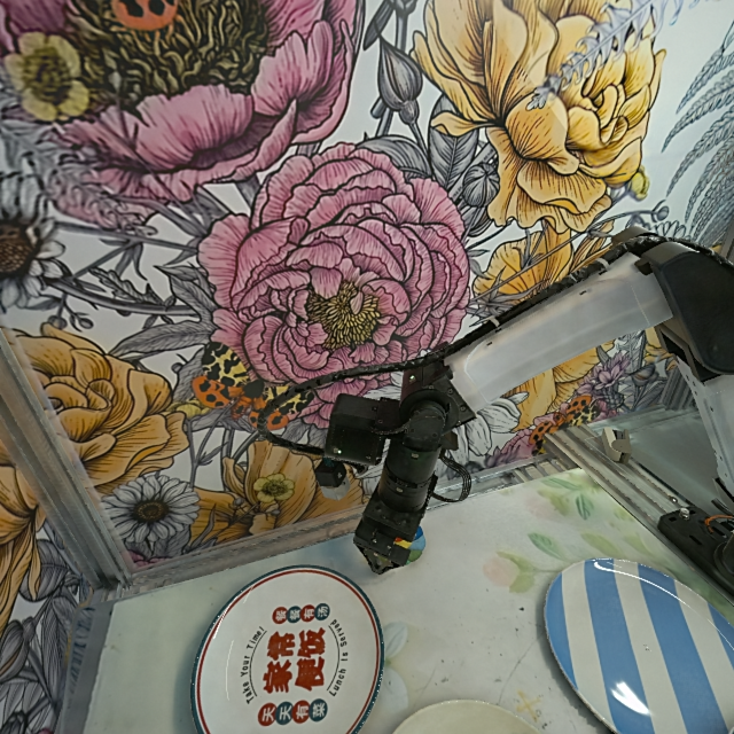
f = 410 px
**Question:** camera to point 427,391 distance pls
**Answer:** Roughly 15.0 inches from the viewpoint.

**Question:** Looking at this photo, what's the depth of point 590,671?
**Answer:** Roughly 16.3 inches.

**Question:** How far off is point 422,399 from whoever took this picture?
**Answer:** Roughly 15.2 inches.

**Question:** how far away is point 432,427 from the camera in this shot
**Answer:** Looks like 15.1 inches.

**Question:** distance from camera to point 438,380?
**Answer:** The camera is 14.7 inches from point 438,380.

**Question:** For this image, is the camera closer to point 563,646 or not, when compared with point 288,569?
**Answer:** Yes.

